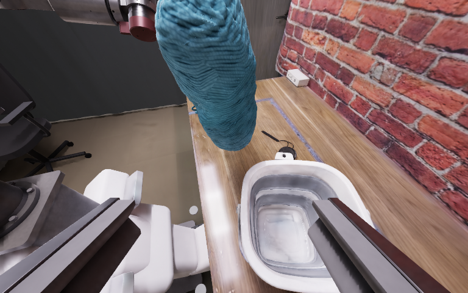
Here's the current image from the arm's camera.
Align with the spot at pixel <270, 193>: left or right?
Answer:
right
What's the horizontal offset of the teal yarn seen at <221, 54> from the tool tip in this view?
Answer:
left: 7 millimetres
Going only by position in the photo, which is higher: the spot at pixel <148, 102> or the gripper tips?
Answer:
the spot at pixel <148, 102>
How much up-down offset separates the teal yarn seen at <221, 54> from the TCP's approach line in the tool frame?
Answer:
up: 98 millimetres
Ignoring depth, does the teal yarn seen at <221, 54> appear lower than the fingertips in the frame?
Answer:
no
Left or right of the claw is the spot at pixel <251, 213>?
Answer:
right
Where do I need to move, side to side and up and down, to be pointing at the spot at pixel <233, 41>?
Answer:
right: 5 millimetres, up: 111 millimetres
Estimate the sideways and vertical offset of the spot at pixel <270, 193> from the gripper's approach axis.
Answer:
right: 109 millimetres, down: 200 millimetres
